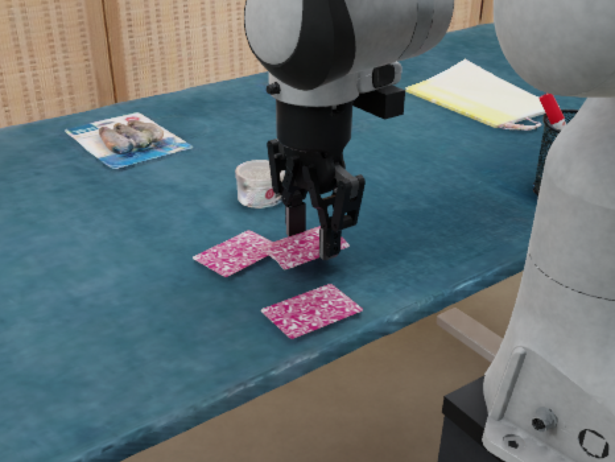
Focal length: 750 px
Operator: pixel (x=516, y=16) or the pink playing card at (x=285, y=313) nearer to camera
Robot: pixel (x=516, y=16)
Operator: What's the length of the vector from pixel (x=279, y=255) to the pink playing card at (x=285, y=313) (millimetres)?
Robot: roughly 73 mm
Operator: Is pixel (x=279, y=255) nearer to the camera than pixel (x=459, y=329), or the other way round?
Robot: pixel (x=279, y=255)
